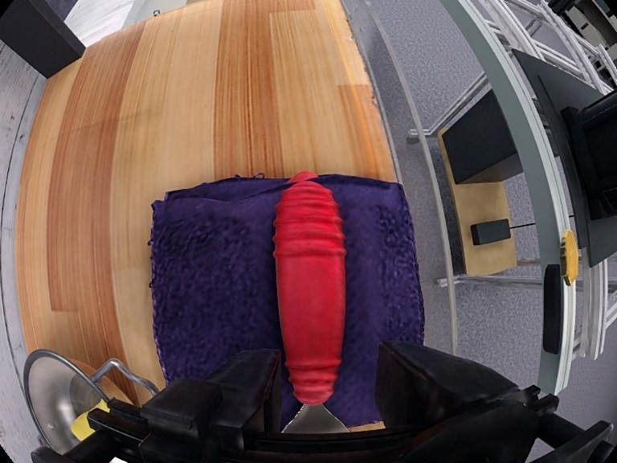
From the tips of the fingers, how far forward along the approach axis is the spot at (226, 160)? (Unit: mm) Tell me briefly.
Around 23 millimeters forward.
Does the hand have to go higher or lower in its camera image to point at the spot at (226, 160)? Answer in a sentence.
That's a move up.
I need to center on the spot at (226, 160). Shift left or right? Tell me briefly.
From what I can see, left.
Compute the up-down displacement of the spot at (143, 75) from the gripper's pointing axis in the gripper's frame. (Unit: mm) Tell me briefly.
142 millimeters up in the wrist view.
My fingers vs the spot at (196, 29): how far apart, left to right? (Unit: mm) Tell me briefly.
78 millimeters left, approximately.
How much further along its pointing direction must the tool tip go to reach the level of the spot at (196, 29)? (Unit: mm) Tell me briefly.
22 millimeters.
